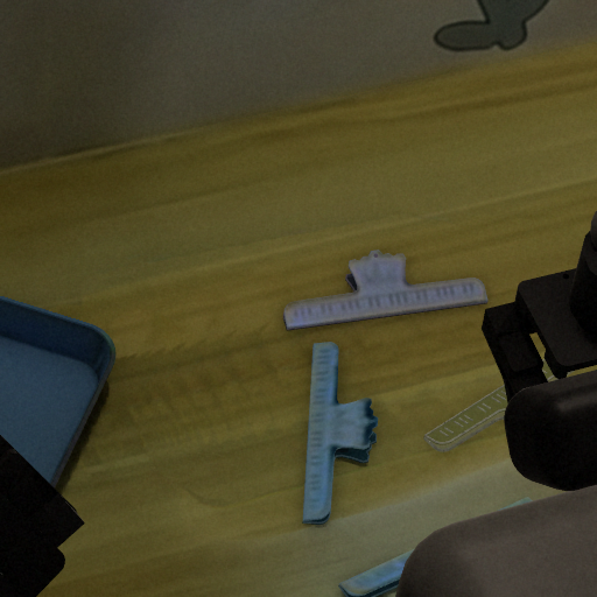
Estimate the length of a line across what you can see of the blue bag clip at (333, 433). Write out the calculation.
Physical size: about 4.6 cm
Edges: (307, 432), (376, 436)
Size in the image = sqrt((376 - 307)^2 + (436 - 432)^2) = 69 px
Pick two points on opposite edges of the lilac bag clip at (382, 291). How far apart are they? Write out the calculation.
Physical size: about 4.9 cm
Edges: (377, 249), (386, 317)
Size in the image = sqrt((386 - 377)^2 + (317 - 249)^2) = 69 px
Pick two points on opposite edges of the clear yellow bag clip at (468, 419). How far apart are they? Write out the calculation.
Physical size: about 1.9 cm
Edges: (463, 410), (477, 433)
Size in the image = sqrt((477 - 463)^2 + (433 - 410)^2) = 27 px
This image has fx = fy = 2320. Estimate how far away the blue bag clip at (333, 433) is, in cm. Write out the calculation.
Depth = focal length * physical size / size in the image = 2320 * 4.6 / 69 = 154.7 cm
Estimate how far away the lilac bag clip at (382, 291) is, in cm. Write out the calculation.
Depth = focal length * physical size / size in the image = 2320 * 4.9 / 69 = 164.8 cm
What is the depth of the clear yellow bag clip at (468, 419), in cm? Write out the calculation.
Depth = focal length * physical size / size in the image = 2320 * 1.9 / 27 = 163.3 cm
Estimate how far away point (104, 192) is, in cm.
165.9
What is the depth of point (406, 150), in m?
1.712
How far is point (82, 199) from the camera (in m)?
1.653
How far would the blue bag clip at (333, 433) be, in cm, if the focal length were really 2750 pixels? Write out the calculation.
Depth = focal length * physical size / size in the image = 2750 * 4.6 / 69 = 183.3 cm
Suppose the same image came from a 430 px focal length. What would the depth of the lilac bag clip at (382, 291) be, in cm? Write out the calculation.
Depth = focal length * physical size / size in the image = 430 * 4.9 / 69 = 30.5 cm
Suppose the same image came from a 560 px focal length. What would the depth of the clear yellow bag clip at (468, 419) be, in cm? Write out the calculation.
Depth = focal length * physical size / size in the image = 560 * 1.9 / 27 = 39.4 cm
